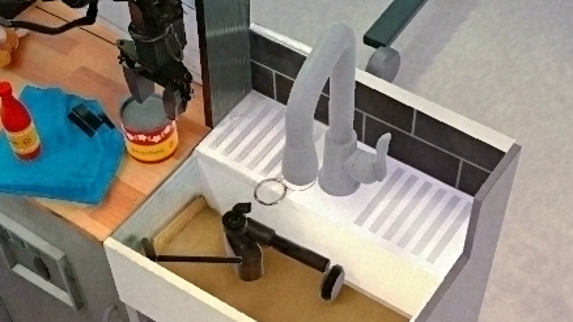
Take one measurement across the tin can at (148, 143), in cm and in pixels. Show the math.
True size ≈ 5.9 cm
Edge pixels: (127, 145), (178, 141)
Size in the image = √((178 - 127)² + (145 - 141)²) = 51 px
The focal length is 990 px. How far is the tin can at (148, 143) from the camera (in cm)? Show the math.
Distance from the camera = focal length · true size / size in the image = 990 · 5.9 / 51 = 114.5 cm
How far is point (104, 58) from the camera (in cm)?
124.1
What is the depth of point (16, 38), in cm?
123.8
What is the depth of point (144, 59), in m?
1.014
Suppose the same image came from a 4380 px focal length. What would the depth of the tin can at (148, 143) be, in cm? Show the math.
Distance from the camera = focal length · true size / size in the image = 4380 · 5.9 / 51 = 506.7 cm
